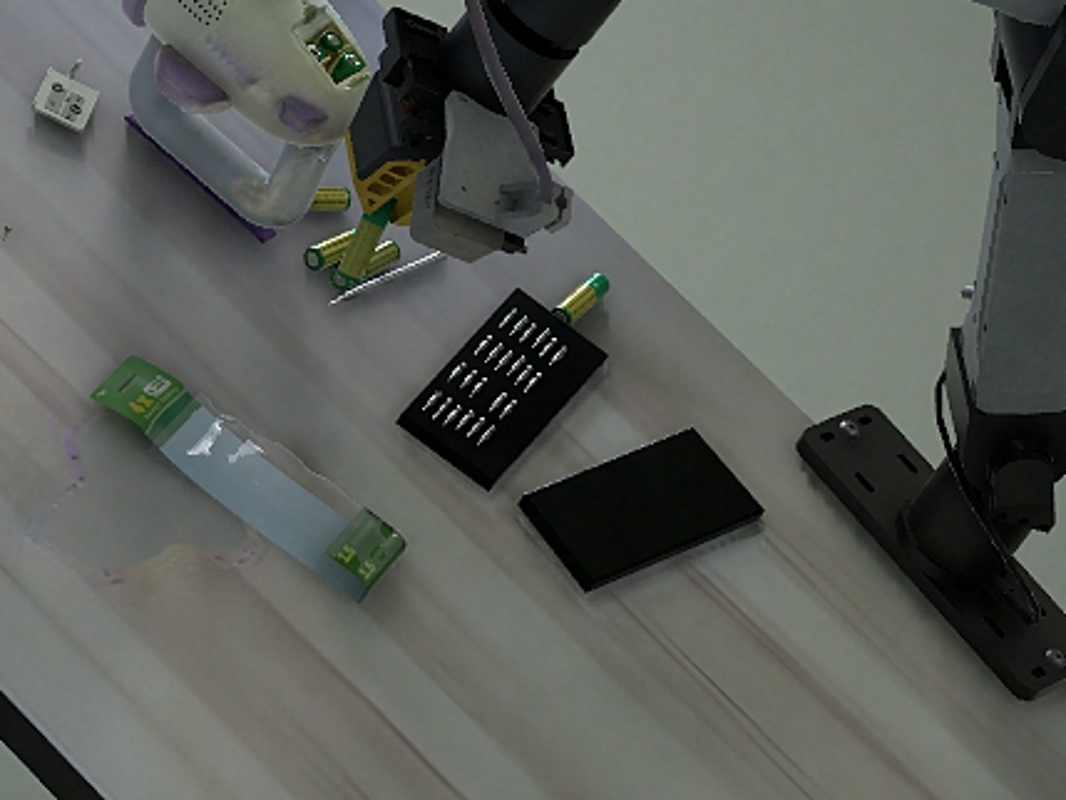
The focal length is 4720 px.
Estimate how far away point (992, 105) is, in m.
4.311
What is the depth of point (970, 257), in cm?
413.1
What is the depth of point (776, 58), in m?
4.220
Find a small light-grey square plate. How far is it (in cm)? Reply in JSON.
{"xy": [68, 100], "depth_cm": 259.5}
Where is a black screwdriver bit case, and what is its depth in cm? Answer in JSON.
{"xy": [530, 363], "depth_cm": 260.0}
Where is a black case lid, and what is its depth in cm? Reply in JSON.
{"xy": [632, 522], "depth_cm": 254.0}
